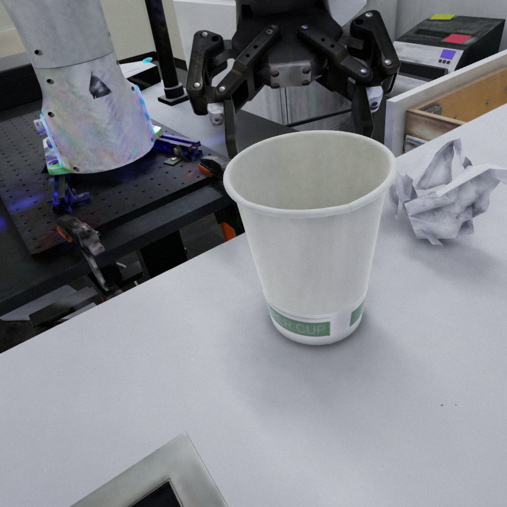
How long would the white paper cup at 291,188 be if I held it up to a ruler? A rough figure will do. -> 12 centimetres
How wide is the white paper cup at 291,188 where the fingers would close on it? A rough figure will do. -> 7 centimetres
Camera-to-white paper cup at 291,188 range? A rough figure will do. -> 26 centimetres
